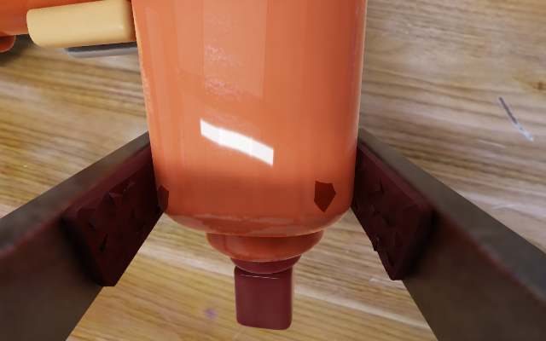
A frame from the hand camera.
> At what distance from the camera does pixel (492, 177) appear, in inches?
Around 6.1 inches.
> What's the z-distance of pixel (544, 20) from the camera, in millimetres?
Maybe 142 millimetres.
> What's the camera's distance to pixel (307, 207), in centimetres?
Roughly 4.2 centimetres.
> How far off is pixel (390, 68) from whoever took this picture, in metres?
Close to 0.152 metres.
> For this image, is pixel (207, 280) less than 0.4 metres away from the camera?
Yes.
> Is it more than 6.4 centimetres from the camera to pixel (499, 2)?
Yes.
